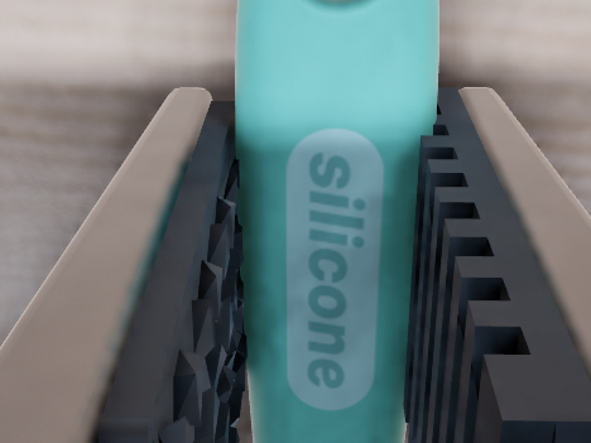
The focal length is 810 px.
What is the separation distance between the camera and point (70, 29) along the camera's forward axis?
0.076m

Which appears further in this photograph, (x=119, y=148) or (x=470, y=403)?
(x=119, y=148)

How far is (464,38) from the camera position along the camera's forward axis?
0.075 meters

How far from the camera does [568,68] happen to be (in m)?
0.077

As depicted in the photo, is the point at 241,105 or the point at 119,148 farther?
the point at 119,148

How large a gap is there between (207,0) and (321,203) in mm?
27

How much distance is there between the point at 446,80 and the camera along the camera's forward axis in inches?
3.05

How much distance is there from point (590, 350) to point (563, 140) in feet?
0.161

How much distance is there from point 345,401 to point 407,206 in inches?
0.71

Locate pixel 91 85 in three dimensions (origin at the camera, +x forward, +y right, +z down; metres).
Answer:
(0.079, -0.020, -0.013)

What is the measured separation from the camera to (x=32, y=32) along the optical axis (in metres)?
0.076

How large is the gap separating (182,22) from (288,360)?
1.30 inches

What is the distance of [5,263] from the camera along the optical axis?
0.089 meters

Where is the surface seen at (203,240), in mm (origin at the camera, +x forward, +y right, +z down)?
(47, -5, 1)

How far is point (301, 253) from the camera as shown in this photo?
0.061 meters

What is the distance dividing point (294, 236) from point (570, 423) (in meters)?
0.031

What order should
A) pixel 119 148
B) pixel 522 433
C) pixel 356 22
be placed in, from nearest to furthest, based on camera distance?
1. pixel 522 433
2. pixel 356 22
3. pixel 119 148

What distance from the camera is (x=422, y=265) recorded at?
0.181 feet

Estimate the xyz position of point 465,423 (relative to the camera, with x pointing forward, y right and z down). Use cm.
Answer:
(3.9, 0.8, 1.0)

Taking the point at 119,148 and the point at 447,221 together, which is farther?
the point at 119,148

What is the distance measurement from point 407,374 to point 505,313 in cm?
2.8

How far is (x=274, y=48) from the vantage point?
54 millimetres

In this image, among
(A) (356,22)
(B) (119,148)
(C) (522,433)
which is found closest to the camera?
(C) (522,433)
